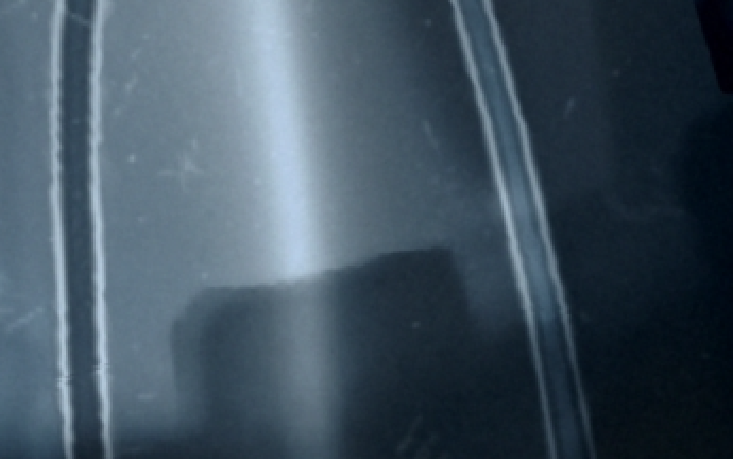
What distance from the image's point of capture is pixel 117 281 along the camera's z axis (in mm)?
798

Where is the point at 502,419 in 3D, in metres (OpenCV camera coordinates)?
(0.019, 0.026, 0.784)

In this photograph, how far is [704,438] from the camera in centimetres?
77.7

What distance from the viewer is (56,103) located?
0.814 metres

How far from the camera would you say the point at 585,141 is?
80.3 centimetres

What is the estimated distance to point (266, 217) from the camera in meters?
0.806

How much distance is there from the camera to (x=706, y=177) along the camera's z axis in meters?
0.795

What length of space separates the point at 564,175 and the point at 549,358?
1.16 inches

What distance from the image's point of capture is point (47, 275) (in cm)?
80.0

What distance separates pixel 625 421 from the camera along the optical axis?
2.564ft

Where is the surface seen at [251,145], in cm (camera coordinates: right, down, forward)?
(-1.7, -1.2, 81.1)

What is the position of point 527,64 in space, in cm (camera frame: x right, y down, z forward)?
(2.3, -2.4, 81.1)

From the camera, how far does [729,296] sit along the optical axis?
30.91 inches
